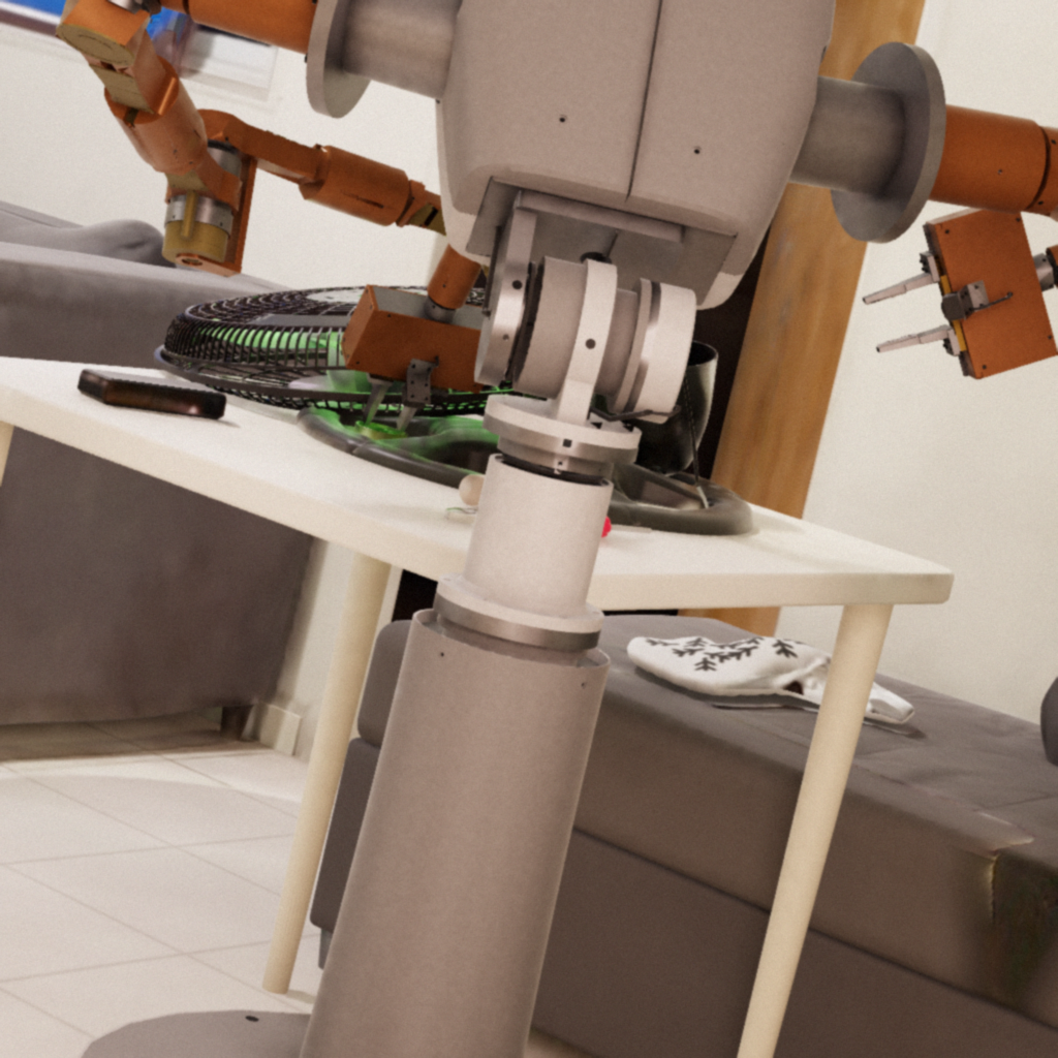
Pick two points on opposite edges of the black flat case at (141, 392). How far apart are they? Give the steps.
Real span ≈ 15.6 cm
Opposite edges: (77, 383), (226, 404)
Apparent span = √((226 - 77)² + (404 - 383)²) = 150 px
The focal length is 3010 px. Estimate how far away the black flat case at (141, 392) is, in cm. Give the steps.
Depth = focal length × real span / apparent span = 3010 × 15.6 / 150 = 313.0 cm
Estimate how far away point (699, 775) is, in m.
3.60
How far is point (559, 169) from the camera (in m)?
2.32
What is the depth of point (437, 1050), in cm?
236.0
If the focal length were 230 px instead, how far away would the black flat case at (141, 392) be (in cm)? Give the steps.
Depth = focal length × real span / apparent span = 230 × 15.6 / 150 = 23.9 cm
